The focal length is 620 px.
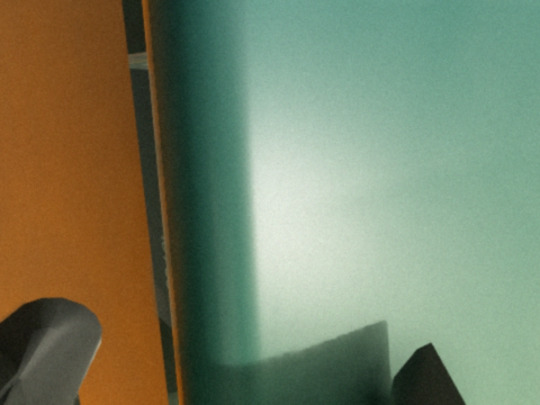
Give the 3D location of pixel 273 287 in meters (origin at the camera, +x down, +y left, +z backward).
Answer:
(0.011, 0.000, -0.078)

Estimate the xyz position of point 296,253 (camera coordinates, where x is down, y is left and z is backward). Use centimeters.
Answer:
(0.6, -0.3, -7.9)

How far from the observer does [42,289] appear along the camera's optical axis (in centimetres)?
18.4

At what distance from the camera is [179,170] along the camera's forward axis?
0.237ft

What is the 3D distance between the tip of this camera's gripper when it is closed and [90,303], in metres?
0.06

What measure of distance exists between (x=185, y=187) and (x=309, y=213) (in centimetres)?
1.7

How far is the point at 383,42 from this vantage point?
7.9cm

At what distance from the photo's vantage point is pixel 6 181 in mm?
194

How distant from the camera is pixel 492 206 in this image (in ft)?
0.33

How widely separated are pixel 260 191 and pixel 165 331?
361 mm

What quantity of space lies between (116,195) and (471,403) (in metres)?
0.07

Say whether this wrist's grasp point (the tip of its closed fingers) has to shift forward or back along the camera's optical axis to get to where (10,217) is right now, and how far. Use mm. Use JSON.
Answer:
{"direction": "forward", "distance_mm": 104}

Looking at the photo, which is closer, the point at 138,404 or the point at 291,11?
the point at 291,11

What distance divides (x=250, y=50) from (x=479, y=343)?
7.0cm

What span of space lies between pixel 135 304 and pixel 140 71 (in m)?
0.20

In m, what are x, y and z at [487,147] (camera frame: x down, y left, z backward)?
(-0.008, -0.034, -0.097)

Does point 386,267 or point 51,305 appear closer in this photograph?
point 51,305

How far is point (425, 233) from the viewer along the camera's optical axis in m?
0.09

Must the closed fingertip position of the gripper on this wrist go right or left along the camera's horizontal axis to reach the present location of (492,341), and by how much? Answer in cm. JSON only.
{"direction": "right", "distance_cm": 4.2}

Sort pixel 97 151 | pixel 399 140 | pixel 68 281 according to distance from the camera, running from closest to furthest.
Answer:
pixel 399 140 < pixel 97 151 < pixel 68 281

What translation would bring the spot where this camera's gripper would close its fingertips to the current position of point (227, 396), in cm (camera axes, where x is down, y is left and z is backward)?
(-0.3, 0.2, 1.5)

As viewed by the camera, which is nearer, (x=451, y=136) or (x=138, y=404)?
(x=451, y=136)

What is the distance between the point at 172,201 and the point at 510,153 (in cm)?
5.7

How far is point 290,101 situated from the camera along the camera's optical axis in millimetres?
73

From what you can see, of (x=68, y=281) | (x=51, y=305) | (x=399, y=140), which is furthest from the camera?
(x=68, y=281)

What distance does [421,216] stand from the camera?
9.2 cm

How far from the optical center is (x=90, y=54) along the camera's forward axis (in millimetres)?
101
